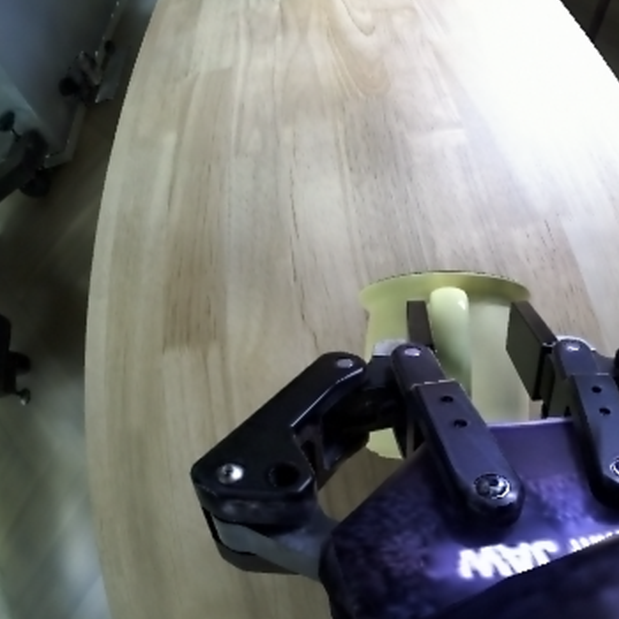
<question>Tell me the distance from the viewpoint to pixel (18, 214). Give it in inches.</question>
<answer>I'd estimate 52 in.</answer>
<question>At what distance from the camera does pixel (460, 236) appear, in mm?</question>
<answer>I'd say 306 mm.</answer>
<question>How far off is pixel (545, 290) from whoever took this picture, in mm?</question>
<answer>Roughly 282 mm from the viewpoint.</answer>
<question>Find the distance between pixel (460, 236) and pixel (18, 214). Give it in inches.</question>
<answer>It's about 60 in.</answer>
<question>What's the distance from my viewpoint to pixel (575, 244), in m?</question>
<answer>Somewhere near 0.29 m.</answer>
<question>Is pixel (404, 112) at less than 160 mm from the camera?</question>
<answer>no</answer>
